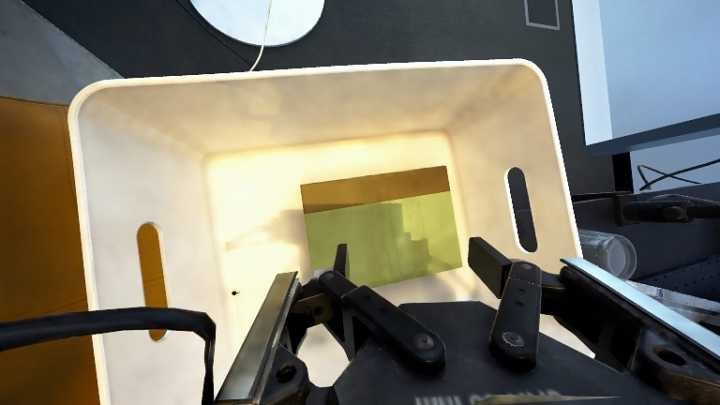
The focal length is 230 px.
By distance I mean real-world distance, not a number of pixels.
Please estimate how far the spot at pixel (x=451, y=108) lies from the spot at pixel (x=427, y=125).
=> 4.6 centimetres
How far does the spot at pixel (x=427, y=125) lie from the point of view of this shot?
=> 33.1 centimetres
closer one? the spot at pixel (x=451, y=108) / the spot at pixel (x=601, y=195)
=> The spot at pixel (x=451, y=108)
